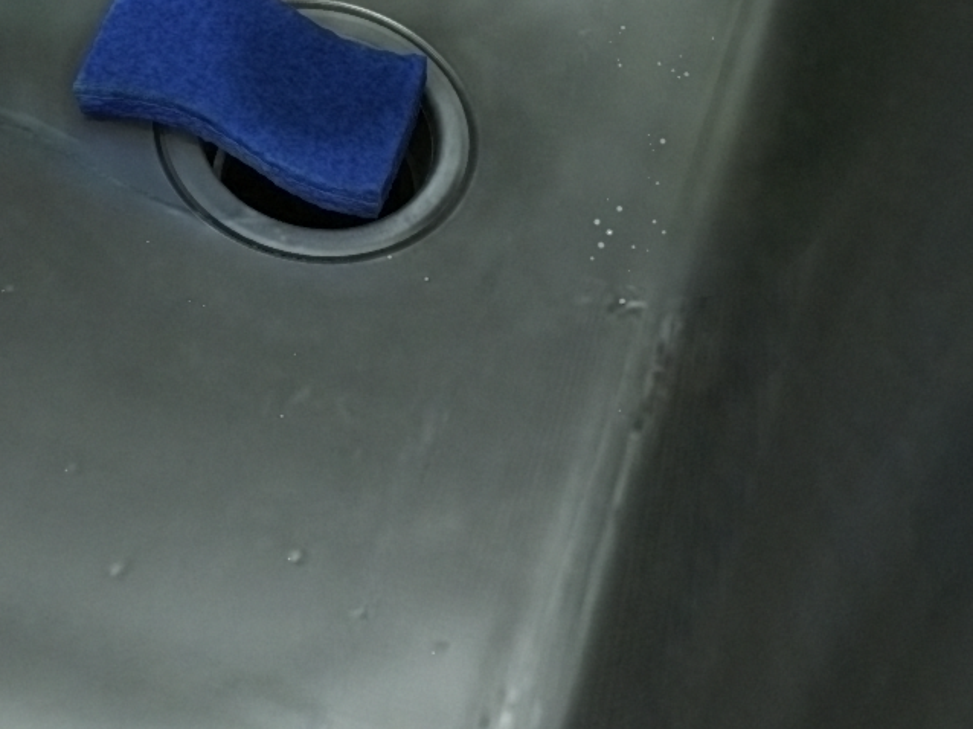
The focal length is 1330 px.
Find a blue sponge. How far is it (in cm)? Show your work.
Location: (281, 72)
Endpoints: (102, 21), (408, 142)
Size in the image = √((408 - 102)² + (142 - 21)²) = 329 px
Actual size ≈ 11.5 cm
Distance from the camera = focal length · actual size / size in the image = 1330 · 11.5 / 329 = 46.5 cm
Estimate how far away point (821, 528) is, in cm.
36.3
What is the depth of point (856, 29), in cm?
55.4
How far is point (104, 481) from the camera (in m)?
0.423
